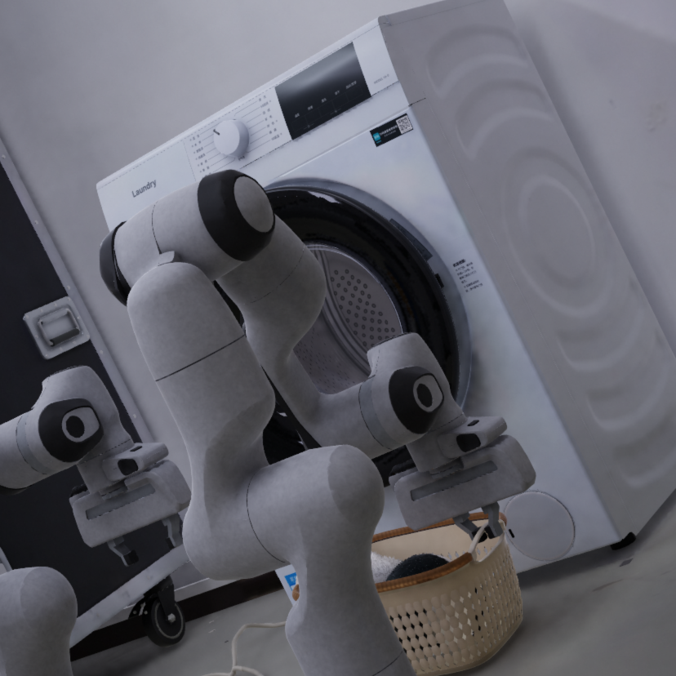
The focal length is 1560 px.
delta depth the power strip cable at (x=237, y=668) vs the surface at (x=93, y=433) (centimeters)?
Answer:
about 46 centimeters
please estimate depth for the surface at (x=544, y=97)
Give it in centimeters.
Answer:
about 255 centimeters
How far is the surface at (x=533, y=370) from where the picture was taken (centimeters)?
Answer:
about 221 centimeters
Report the point-to-point distance between the surface at (x=533, y=370) and the power strip cable at (x=237, y=668). Give it in centimeters.
Answer:
about 80 centimeters
Which is the more faraway one, the surface at (x=432, y=480) or the surface at (x=616, y=311)?
Answer:
the surface at (x=616, y=311)
Could you work out the distance between the surface at (x=544, y=97) and the surface at (x=432, y=480) (centimeters)?
Answer:
about 78 centimeters
Give me the depth of the surface at (x=544, y=258). Give it in centimeters.
Answer:
about 234 centimeters
How far into the scene is the surface at (x=164, y=463), counting from the camera (centimeters)?
Answer:
about 222 centimeters
